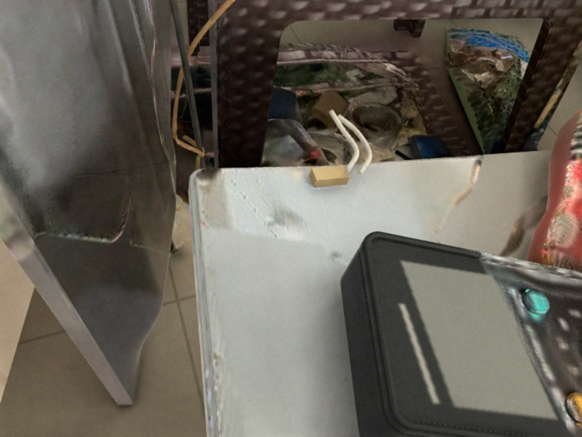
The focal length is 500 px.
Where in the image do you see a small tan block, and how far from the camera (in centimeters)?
(339,176), 24.2 centimeters

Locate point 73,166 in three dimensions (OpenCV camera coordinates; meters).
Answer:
(-0.152, -0.036, 0.350)

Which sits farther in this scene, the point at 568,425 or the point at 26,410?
the point at 26,410

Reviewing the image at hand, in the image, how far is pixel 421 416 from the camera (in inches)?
5.77

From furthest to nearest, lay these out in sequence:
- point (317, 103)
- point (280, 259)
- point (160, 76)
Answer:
point (317, 103), point (160, 76), point (280, 259)

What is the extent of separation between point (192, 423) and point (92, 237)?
319 millimetres

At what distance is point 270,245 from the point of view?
217mm

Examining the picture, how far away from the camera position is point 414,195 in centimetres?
25.4

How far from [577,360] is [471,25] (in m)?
1.188

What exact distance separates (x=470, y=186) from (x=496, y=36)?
1016 mm

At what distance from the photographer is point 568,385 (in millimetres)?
164

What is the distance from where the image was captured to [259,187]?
235mm

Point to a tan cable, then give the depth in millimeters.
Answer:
(177, 91), 506 millimeters

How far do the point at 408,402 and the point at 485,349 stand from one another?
0.116ft

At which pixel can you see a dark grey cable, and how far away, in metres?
(175,18), 0.419 metres

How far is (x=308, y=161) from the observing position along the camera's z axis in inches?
28.82

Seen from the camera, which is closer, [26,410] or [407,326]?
[407,326]

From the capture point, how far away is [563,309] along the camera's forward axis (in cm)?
18.2

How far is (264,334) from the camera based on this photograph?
0.192 meters

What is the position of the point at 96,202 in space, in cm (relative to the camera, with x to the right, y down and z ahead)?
(-15.1, -1.2, 39.0)
